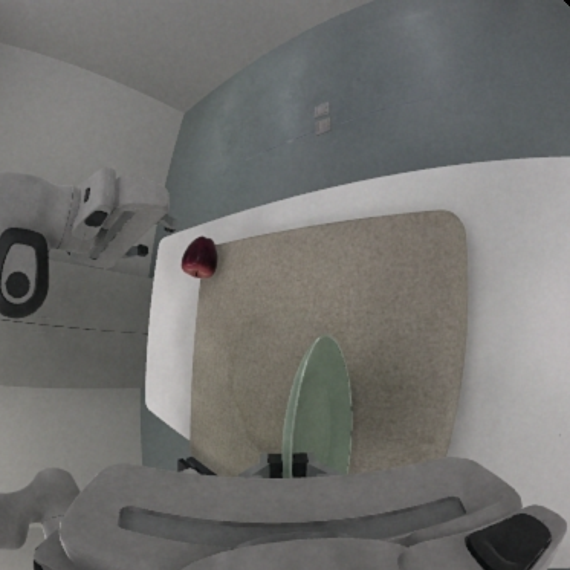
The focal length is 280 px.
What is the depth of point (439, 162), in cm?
95.0
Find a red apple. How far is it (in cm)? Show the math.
Location: (204, 249)
Opposite edges: (194, 278), (207, 238)
Size in pixels = sqrt((207 - 194)**2 + (278 - 238)**2) = 42 px
Actual size ~ 7.7 cm
Depth = focal length * actual size / size in pixels = 280 * 7.7 / 42 = 51.3 cm
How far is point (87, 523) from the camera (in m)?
0.066
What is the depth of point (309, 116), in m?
1.461
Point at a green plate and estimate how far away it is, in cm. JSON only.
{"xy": [324, 416], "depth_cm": 26.0}
